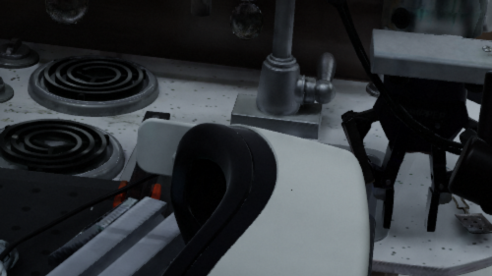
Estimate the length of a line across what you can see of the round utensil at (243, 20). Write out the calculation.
Actual span ≈ 3.5 cm
Opposite edges: (230, 20), (262, 20)
Apparent span = 262 - 230 = 32 px
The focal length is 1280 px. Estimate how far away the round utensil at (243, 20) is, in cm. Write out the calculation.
Distance from the camera = focal length × actual span / apparent span = 1280 × 3.5 / 32 = 140.0 cm
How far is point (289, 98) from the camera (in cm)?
130.6
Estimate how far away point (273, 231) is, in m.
0.57
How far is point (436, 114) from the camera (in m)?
1.12
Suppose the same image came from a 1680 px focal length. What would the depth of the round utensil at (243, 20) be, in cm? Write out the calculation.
Distance from the camera = focal length × actual span / apparent span = 1680 × 3.5 / 32 = 183.8 cm
